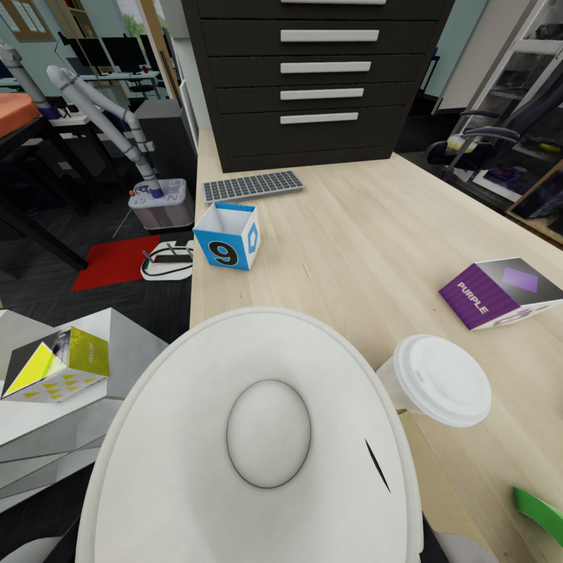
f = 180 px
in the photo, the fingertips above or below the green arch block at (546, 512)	above
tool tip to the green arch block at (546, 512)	302 millimetres
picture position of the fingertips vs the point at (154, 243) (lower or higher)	lower
